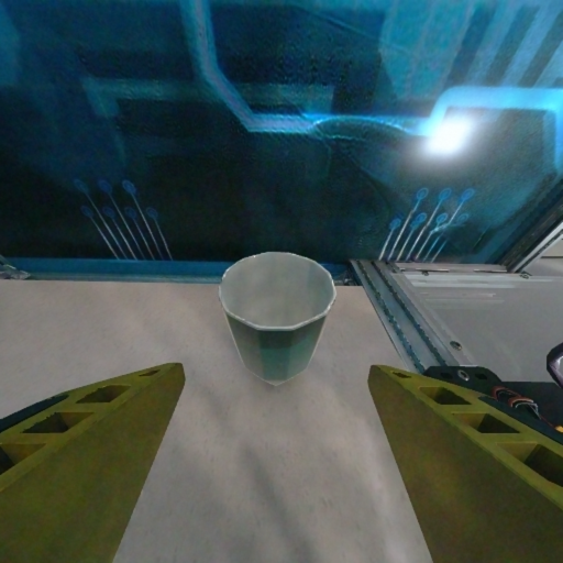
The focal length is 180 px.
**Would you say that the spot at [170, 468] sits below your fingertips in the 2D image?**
yes

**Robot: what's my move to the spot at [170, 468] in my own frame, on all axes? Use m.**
left by 0.08 m, down by 0.11 m and forward by 0.01 m

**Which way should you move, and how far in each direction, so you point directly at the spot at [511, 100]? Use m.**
right by 0.29 m and up by 0.21 m

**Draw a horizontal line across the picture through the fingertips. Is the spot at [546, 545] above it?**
no

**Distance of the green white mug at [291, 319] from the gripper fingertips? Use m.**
~0.12 m

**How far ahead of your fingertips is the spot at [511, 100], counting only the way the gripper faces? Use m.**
~0.20 m

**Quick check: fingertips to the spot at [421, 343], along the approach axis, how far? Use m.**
~0.11 m

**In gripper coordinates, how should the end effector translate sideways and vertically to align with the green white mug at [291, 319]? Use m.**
right by 0.02 m and down by 0.04 m

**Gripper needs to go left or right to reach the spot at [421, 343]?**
right

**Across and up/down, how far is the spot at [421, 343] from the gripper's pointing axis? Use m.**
right by 0.18 m and down by 0.07 m

